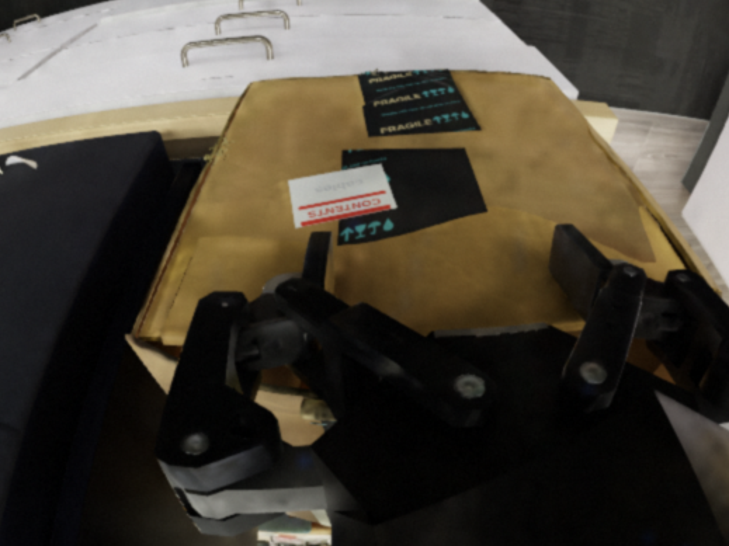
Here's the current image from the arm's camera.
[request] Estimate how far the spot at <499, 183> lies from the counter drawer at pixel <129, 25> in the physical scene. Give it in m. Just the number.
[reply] 0.746
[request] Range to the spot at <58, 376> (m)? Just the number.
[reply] 0.188
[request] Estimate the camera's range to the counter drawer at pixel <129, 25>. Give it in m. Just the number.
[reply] 0.605
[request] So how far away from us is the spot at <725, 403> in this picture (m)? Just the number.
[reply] 0.072
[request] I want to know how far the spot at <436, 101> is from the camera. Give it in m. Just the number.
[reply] 0.263
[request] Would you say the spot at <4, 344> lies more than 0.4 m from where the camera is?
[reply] no
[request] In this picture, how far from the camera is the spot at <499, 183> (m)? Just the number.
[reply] 0.207
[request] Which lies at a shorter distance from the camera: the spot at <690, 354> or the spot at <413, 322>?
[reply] spot at <690, 354>
